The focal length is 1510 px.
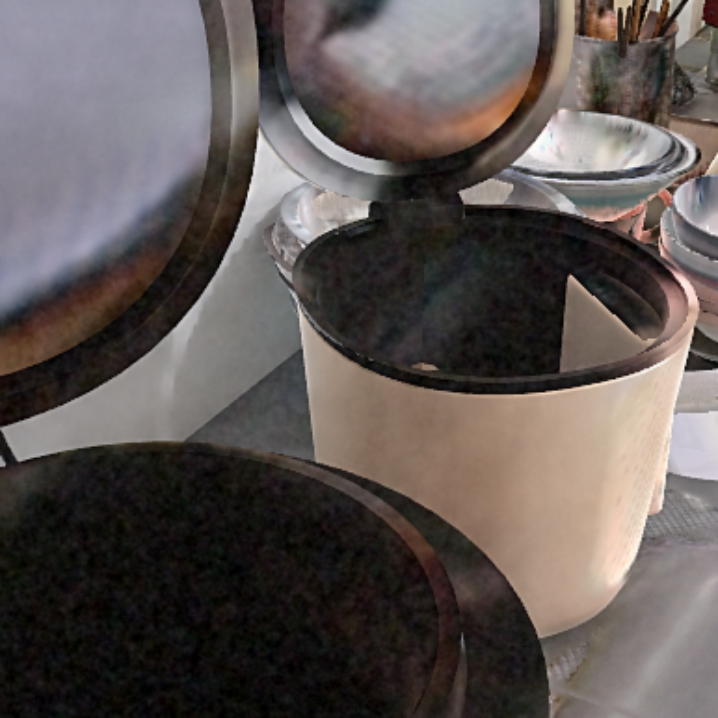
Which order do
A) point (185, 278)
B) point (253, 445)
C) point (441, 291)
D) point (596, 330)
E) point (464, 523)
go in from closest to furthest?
point (185, 278), point (464, 523), point (596, 330), point (441, 291), point (253, 445)

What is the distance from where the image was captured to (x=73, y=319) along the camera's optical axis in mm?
661

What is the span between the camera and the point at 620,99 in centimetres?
132.0

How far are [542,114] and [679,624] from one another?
1.046 ft

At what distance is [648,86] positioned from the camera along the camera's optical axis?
1.32 metres

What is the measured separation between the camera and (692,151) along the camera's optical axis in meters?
1.21

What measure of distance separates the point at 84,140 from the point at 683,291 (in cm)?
36.5

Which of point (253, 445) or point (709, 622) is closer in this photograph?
point (709, 622)

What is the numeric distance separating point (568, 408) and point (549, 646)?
174 mm

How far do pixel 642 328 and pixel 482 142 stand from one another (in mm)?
164

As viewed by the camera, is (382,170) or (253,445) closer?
(382,170)

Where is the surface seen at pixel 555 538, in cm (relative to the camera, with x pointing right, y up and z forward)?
(10.4, -9.5, 80.2)

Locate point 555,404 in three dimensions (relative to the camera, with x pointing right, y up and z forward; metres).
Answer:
(0.098, -0.023, 0.749)

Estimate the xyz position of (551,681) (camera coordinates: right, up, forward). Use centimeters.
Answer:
(10.6, -17.6, 83.5)

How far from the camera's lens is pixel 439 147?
2.992ft

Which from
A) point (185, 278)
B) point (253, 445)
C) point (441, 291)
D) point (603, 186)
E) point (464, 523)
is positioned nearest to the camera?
point (185, 278)

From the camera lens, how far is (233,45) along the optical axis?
652 millimetres

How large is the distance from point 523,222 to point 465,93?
0.285ft

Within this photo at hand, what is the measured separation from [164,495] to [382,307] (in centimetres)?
28.6

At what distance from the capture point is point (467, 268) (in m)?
0.94

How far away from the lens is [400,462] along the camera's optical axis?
77.8 centimetres

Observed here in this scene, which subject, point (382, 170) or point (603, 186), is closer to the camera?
point (382, 170)

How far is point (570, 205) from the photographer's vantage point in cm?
107.9
